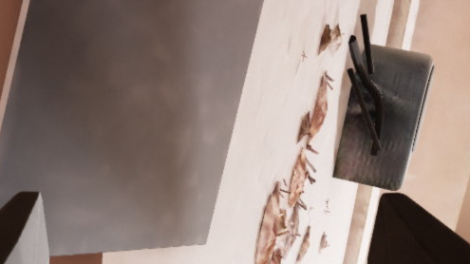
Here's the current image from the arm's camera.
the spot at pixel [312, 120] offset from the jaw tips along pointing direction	8.7 in.
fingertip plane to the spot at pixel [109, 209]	1.4 in.
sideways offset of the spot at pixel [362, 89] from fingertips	Right by 4.0 in.
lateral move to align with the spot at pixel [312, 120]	Right by 2.2 in.
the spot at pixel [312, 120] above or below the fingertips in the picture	Above.
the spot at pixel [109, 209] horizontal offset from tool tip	Left by 0.7 in.
